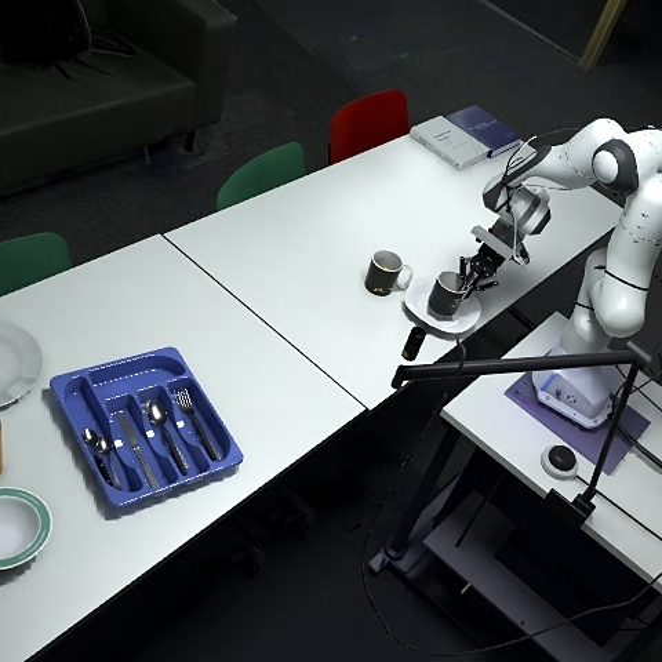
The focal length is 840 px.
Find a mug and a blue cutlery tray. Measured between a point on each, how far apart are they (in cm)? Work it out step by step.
Mug: pixel (446, 302), depth ~ 224.5 cm
Blue cutlery tray: pixel (90, 400), depth ~ 176.3 cm
Difference in the image plane ~ 79.5 cm
Depth difference = 224.5 - 176.3 = 48.2 cm
Distance = sqrt(difference in the image plane**2 + depth difference**2) = sqrt(79.5**2 + 48.2**2) = 93.0 cm
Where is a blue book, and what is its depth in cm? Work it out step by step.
Location: (479, 123)
Edge pixels: (463, 109), (508, 150)
Size in the image = sqrt((508 - 463)**2 + (150 - 109)**2) = 61 px
Physical size ~ 23.9 cm
Distance from the camera = focal length * physical size / size in the image = 840 * 23.9 / 61 = 329.1 cm
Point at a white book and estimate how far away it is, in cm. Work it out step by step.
Location: (448, 148)
Edge pixels: (422, 124), (478, 162)
Size in the image = sqrt((478 - 422)**2 + (162 - 124)**2) = 68 px
Physical size ~ 24.2 cm
Distance from the camera = focal length * physical size / size in the image = 840 * 24.2 / 68 = 298.9 cm
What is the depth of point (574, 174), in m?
1.902
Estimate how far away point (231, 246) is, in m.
2.266
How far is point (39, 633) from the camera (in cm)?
142.0
